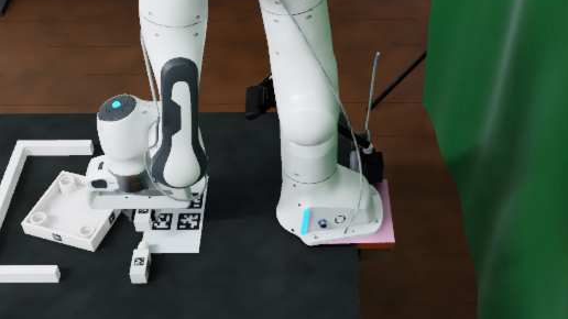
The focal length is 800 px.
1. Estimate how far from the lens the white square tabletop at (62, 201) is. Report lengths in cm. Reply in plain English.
174 centimeters, roughly.
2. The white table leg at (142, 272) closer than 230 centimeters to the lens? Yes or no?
Yes.
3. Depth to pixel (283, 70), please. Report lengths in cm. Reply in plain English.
About 136 centimeters from the camera.
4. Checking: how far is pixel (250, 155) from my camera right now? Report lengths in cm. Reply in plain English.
183 centimeters from the camera.
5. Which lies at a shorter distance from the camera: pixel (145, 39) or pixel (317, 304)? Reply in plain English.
Pretty sure it's pixel (145, 39).
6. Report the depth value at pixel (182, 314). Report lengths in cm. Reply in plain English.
Pixel (182, 314) sits about 152 centimeters away.
